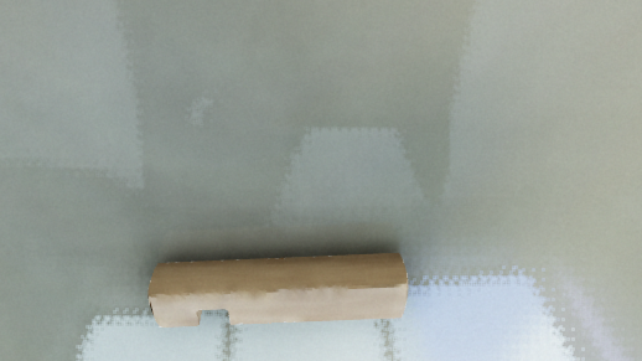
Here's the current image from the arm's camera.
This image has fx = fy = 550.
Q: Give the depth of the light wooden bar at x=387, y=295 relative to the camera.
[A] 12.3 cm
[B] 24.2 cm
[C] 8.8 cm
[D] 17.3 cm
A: A
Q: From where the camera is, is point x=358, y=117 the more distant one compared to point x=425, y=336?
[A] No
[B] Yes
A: A
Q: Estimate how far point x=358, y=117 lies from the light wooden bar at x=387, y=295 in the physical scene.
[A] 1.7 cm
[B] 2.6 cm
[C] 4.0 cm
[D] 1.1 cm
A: C
